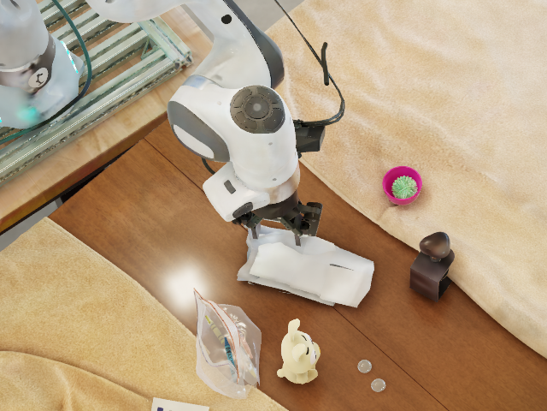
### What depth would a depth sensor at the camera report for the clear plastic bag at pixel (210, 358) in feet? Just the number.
6.4

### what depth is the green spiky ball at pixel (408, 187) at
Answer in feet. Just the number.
6.6

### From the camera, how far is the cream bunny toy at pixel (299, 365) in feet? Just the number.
6.0

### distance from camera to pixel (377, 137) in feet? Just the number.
6.9

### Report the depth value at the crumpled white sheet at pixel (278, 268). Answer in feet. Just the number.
6.5

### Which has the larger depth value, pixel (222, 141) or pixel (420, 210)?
pixel (420, 210)

